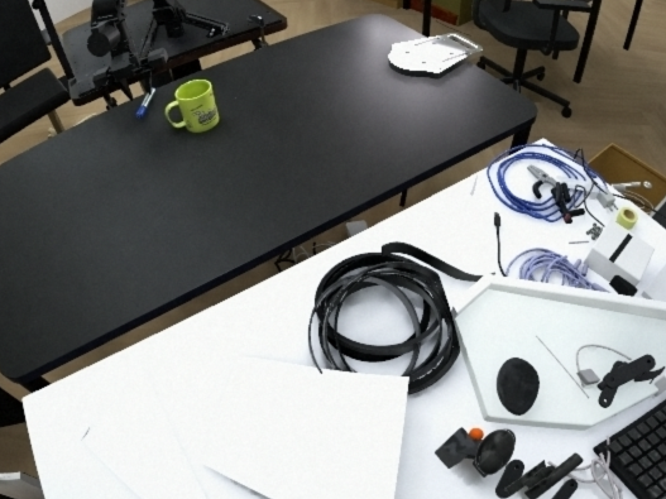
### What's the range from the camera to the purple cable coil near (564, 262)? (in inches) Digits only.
29.9

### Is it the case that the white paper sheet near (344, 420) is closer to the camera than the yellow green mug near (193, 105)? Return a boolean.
True

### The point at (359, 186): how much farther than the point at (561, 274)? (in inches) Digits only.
4.8

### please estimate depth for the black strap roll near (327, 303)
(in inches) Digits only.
28.4

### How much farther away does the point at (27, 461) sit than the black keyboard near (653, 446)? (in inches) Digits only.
26.9

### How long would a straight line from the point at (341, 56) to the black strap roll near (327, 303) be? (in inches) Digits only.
30.8

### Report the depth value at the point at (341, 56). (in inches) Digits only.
47.1

